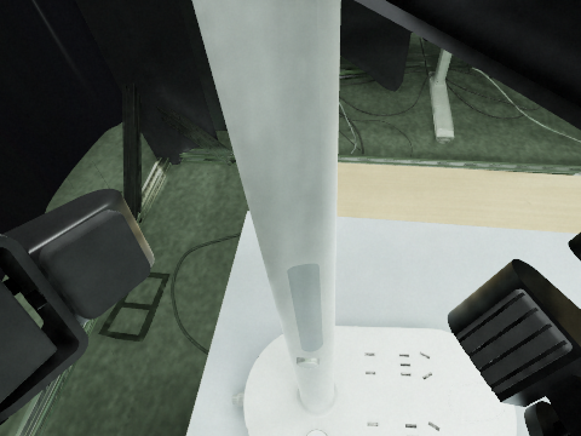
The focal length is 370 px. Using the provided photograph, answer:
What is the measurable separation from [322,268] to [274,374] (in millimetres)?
187

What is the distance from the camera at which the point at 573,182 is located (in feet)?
1.312

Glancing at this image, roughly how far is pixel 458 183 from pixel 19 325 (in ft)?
1.381

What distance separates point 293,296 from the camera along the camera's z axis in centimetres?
10.8

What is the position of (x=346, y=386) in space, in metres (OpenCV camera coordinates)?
(0.038, 0.114, 0.250)

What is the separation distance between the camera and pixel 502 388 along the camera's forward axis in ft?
0.264

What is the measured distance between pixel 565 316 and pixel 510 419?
0.661ft

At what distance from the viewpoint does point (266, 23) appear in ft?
0.154

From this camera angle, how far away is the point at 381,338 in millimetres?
267

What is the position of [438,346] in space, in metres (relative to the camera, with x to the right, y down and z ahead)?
(0.106, 0.092, 0.260)

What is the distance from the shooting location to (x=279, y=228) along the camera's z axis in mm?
82

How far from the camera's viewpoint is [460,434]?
22.7 centimetres

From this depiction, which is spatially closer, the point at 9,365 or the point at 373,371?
the point at 9,365

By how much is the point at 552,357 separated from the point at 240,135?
0.246 ft

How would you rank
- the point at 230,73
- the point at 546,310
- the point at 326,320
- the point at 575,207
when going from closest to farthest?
the point at 230,73 < the point at 546,310 < the point at 326,320 < the point at 575,207

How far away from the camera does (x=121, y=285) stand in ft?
0.286

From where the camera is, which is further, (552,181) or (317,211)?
(552,181)

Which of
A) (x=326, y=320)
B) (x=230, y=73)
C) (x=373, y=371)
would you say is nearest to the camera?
(x=230, y=73)

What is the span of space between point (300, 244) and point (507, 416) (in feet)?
0.758

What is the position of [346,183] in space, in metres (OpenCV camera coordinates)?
(0.066, -0.040, 0.428)

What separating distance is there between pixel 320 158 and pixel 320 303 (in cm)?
6.0

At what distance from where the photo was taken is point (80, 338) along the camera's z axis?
8.4 centimetres

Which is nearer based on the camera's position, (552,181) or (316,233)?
(316,233)
